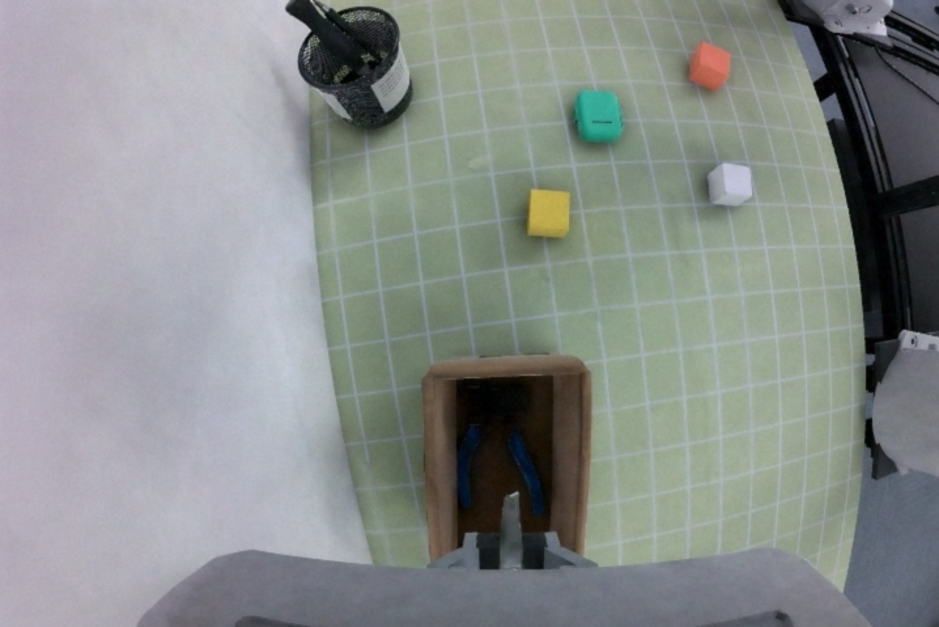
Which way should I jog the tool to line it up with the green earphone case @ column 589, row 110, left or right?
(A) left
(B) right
B
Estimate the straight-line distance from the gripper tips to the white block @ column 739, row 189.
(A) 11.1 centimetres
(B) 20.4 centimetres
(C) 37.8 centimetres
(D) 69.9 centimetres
C
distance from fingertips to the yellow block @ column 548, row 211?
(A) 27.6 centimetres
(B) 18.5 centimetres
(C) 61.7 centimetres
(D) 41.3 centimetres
A
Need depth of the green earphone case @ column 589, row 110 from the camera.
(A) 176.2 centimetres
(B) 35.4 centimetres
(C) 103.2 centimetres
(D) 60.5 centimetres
B
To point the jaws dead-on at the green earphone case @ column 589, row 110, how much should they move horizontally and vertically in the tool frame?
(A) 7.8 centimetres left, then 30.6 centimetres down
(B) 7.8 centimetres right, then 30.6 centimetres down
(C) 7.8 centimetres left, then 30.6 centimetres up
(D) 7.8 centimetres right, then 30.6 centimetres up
D
